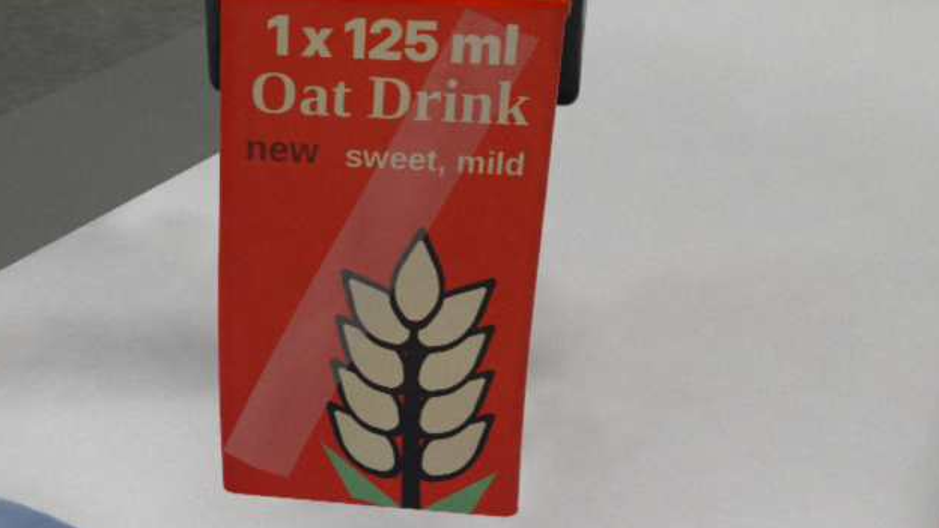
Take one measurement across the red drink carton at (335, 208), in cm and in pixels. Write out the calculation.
True size ≈ 4.8 cm
Edge pixels: (219, 199), (542, 226)
Apparent size = √((542 - 219)² + (226 - 199)²) = 324 px
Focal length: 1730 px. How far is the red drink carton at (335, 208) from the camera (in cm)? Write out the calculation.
Distance = focal length × true size / apparent size = 1730 × 4.8 / 324 = 25.6 cm
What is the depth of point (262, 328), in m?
0.264
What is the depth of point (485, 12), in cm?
23.7
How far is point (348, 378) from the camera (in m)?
0.266
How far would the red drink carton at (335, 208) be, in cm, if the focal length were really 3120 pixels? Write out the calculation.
Distance = focal length × true size / apparent size = 3120 × 4.8 / 324 = 46.2 cm
